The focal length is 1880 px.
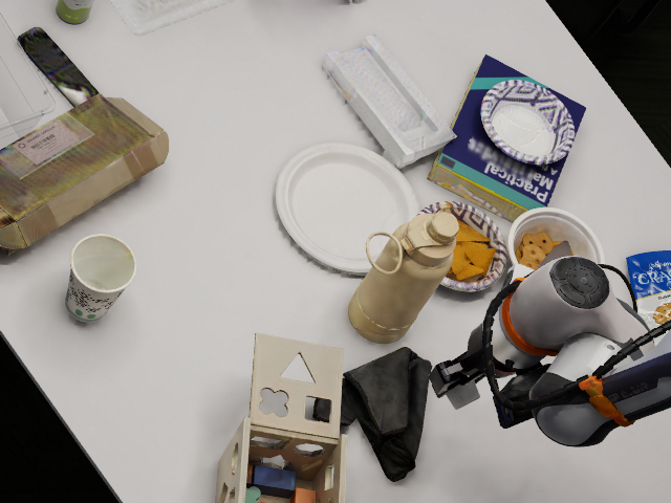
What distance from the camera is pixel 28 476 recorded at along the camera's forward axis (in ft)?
10.549

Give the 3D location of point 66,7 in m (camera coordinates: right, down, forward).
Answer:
(-0.395, -0.358, 2.763)

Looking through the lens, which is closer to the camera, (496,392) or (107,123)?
(496,392)

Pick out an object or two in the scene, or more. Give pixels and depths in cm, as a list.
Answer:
- black cloth (396, 393): 259.6 cm
- wooden shape sorter (263, 375): 244.5 cm
- brown box (35, 204): 253.0 cm
- paper cup (96, 253): 252.4 cm

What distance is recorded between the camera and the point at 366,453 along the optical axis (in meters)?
2.582

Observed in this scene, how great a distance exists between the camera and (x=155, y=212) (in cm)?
267.5

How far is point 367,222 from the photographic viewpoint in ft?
9.098

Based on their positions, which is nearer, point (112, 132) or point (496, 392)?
point (496, 392)

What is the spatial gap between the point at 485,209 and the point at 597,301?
2.361 feet

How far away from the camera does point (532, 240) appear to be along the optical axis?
2.813m

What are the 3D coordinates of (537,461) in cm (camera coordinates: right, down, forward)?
(28.5, 29.7, 265.7)

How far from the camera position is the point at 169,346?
2.574 metres

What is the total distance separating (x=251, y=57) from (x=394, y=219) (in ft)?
1.110

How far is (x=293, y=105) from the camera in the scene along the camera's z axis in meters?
2.843

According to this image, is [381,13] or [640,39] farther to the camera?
[640,39]

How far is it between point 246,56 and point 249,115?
11.0 cm

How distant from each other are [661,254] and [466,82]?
40.9 cm

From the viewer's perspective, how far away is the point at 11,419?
128.25 inches
